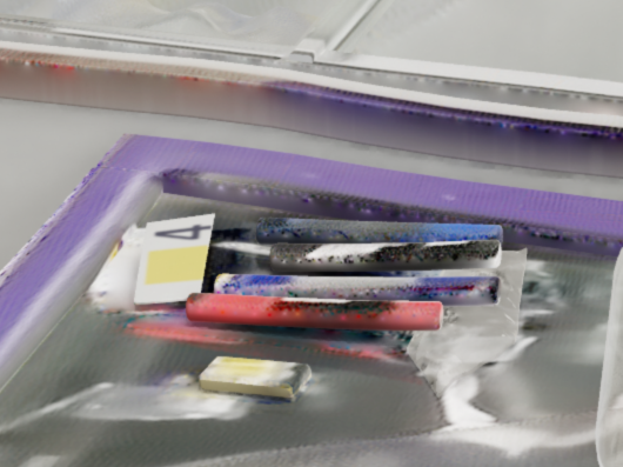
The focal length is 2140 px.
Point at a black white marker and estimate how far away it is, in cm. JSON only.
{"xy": [300, 258], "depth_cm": 127.3}
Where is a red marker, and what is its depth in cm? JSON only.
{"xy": [321, 318], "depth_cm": 121.3}
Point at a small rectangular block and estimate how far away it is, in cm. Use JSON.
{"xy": [269, 373], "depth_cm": 117.7}
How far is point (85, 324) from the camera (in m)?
1.252
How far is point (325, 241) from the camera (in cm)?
129.2
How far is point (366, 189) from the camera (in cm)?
133.9
